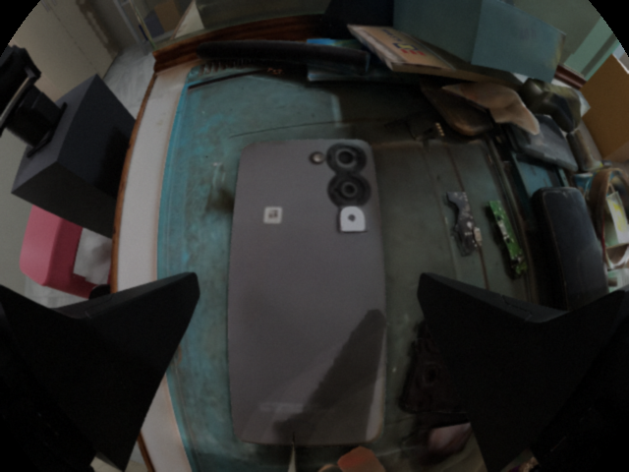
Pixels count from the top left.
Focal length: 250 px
How far back from the lens is the spot at pixel (410, 437)? Use a full sentence.
Answer: The scene depth at the spot at pixel (410, 437) is 0.092 m.
In this picture, how far from the camera is the light blue box at (489, 24)? Use a full sentence.
Answer: The range from the camera to the light blue box at (489, 24) is 0.073 m.
i need the depth for the grey phone back cover at (280, 273)
Use a full sentence.
Answer: From the lens, the grey phone back cover at (280, 273) is about 0.112 m away.
